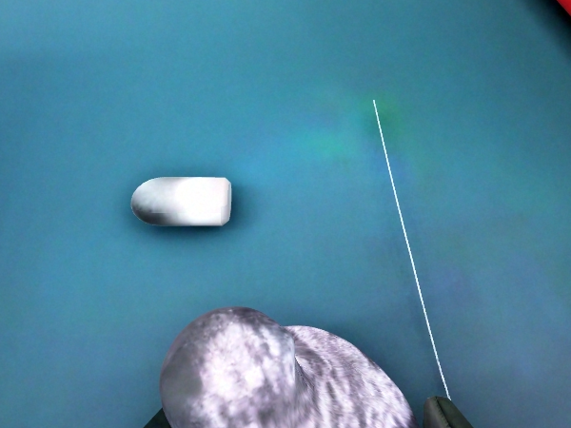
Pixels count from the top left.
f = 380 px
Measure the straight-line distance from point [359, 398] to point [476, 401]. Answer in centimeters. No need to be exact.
6 cm.
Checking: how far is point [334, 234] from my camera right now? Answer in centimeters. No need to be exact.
15 cm.
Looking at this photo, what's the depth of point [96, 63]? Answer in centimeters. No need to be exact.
18 cm.
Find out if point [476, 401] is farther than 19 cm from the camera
No.
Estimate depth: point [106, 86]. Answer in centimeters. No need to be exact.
18 cm.
